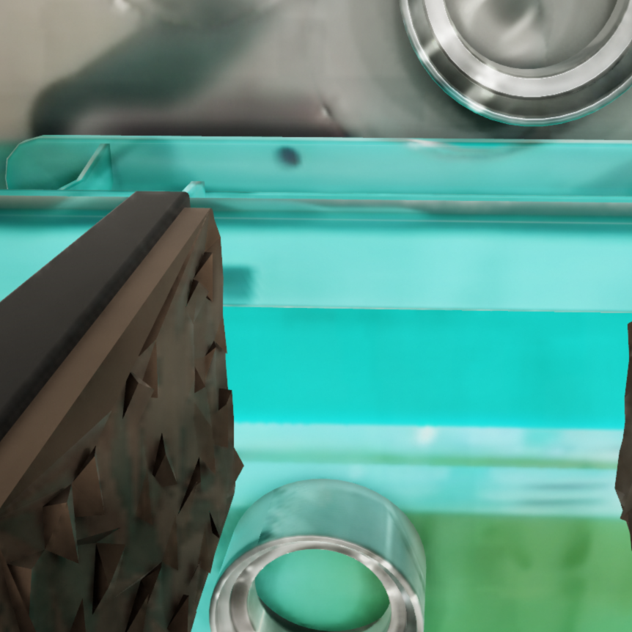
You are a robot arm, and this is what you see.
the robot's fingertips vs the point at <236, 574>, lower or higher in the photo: Higher
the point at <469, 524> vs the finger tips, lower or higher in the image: Lower
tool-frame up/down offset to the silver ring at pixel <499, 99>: Down by 17mm
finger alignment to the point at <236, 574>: Left by 63mm and down by 171mm
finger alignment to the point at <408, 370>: Left by 6mm and down by 110mm
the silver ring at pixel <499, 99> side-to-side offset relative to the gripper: Right by 20mm
